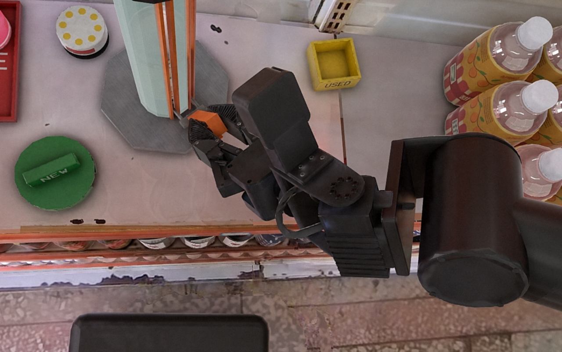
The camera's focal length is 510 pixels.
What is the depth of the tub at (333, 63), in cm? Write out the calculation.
Physical size ≈ 6.7 cm
Edges: (330, 39), (336, 88)
Size in pixels = √((336 - 330)² + (88 - 39)²) = 49 px
Distance = focal length × physical size / size in pixels = 510 × 6.7 / 49 = 69.7 cm
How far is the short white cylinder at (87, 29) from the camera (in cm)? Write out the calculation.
Physical size ≈ 5.9 cm
Edges: (61, 42), (104, 21)
Size in pixels = √((104 - 61)² + (42 - 21)²) = 48 px
Distance = focal length × physical size / size in pixels = 510 × 5.9 / 48 = 62.7 cm
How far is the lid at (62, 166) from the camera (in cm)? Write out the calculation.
Physical size ≈ 9.1 cm
Edges: (27, 201), (83, 146)
Size in pixels = √((83 - 27)² + (201 - 146)²) = 78 px
Distance = focal length × physical size / size in pixels = 510 × 9.1 / 78 = 59.5 cm
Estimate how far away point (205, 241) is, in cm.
85.7
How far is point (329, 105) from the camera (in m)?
0.715
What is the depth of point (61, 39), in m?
0.636
